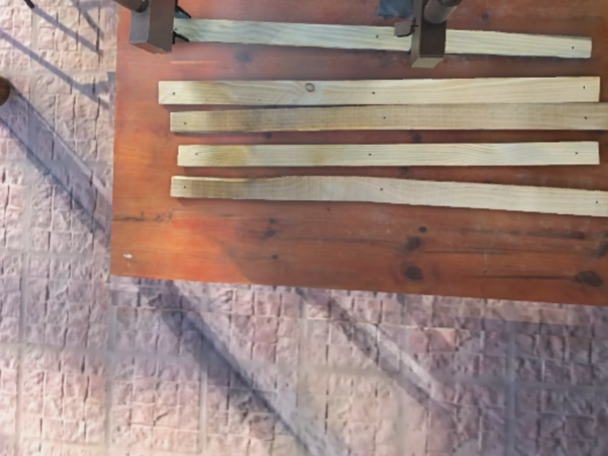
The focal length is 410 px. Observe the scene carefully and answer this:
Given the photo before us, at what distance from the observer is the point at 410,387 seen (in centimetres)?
182.9

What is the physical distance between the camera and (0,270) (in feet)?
5.493

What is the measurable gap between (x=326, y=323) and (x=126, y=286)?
833mm

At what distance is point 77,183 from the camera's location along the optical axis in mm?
1623

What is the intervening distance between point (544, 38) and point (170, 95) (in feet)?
2.646

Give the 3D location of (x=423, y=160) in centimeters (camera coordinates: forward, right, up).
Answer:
(90.8, 25.2, 15.5)

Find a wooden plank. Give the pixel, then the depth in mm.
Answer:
(346, 38), 843 mm

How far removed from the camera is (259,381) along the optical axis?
70.97 inches

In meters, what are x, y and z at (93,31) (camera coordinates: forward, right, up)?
(1.509, -0.895, 0.829)

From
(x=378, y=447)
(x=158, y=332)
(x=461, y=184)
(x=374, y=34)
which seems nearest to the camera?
(x=374, y=34)

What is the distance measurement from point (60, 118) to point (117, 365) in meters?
1.068

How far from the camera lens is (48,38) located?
150.4 cm

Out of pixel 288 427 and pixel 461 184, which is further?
pixel 288 427

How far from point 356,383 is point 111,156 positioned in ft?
4.440

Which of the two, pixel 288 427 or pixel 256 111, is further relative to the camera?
pixel 288 427

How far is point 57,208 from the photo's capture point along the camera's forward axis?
1638 millimetres

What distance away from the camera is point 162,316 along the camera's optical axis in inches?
68.49

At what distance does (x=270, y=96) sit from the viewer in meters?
0.860
